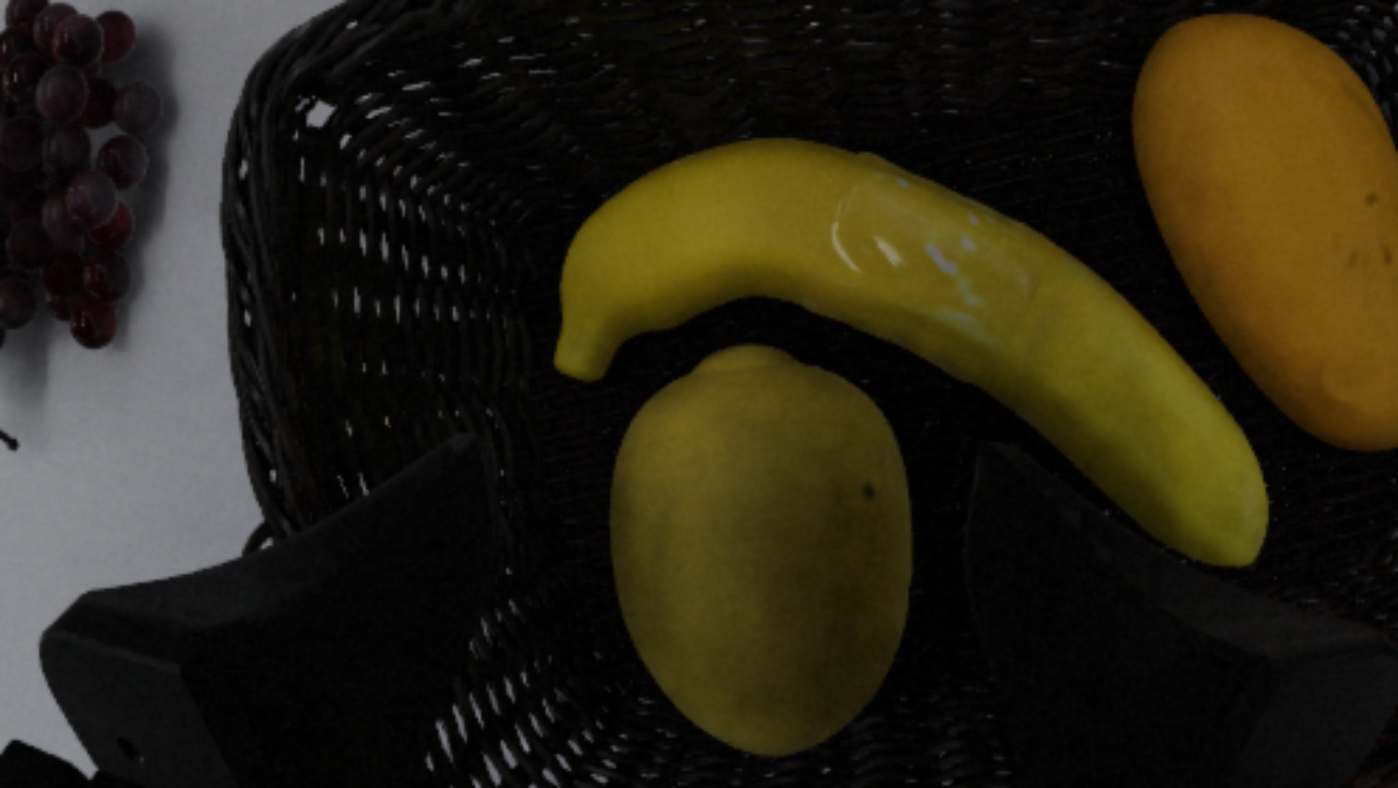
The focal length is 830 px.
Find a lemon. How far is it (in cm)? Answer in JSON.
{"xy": [763, 507], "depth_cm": 14.0}
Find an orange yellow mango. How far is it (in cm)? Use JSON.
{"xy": [1348, 350], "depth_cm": 14.9}
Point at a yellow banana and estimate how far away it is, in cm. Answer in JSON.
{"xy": [1101, 409], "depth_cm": 15.9}
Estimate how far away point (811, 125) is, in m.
0.19
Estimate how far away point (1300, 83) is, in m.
0.14
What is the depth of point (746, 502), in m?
0.14
